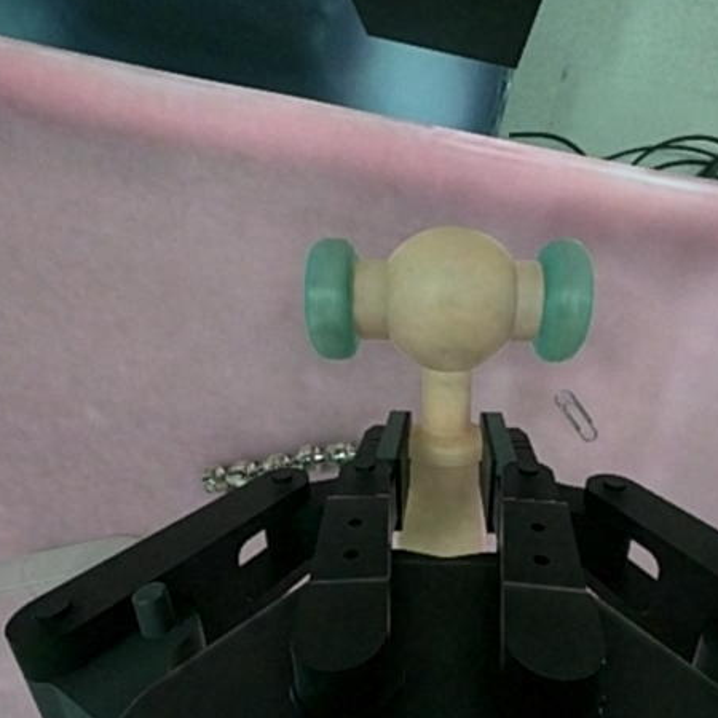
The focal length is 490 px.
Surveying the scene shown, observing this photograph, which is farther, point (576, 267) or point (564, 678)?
point (576, 267)

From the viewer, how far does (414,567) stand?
0.079 meters

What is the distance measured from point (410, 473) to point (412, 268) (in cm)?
6.4

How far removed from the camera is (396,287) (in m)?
0.125

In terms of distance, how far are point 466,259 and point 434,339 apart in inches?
0.80

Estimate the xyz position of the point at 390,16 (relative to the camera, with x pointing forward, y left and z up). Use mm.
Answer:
(436, -31, 268)

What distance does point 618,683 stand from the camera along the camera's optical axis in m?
0.054

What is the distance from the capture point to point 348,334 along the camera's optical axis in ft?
0.428

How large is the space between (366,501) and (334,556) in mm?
17

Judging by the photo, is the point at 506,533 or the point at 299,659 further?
the point at 506,533

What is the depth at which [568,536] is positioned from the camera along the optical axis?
0.075 meters

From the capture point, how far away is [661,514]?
87 millimetres

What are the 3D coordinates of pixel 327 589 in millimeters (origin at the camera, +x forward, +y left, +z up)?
(64, 4, -32)

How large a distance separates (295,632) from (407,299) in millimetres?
83

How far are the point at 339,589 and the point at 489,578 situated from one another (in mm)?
27

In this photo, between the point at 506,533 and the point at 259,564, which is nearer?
the point at 506,533

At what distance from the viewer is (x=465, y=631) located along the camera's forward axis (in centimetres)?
6.5

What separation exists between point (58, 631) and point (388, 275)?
9.8 centimetres

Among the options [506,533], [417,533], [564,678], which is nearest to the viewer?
[564,678]

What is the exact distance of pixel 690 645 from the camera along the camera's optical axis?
0.074 metres

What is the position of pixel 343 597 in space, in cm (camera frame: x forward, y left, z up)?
(6.3, 0.2, -3.3)

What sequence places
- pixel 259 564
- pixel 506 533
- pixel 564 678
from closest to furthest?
1. pixel 564 678
2. pixel 506 533
3. pixel 259 564

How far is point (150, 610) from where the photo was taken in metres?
0.076
